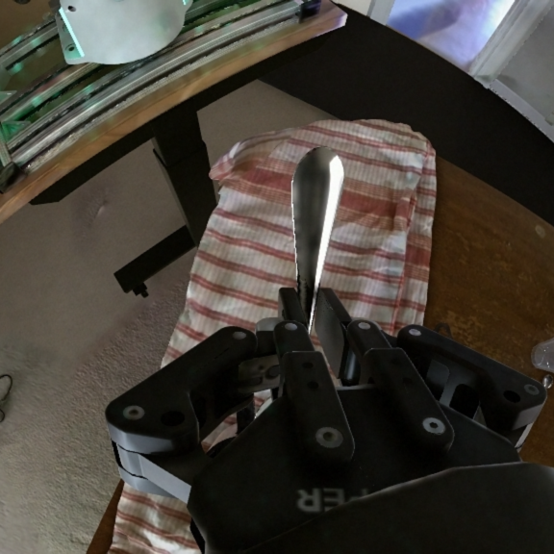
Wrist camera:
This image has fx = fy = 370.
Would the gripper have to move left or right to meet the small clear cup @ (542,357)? right
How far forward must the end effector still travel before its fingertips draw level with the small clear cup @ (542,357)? 14.4 centimeters
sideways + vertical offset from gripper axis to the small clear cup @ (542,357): 37.2 centimeters to the right, 14.8 centimeters down
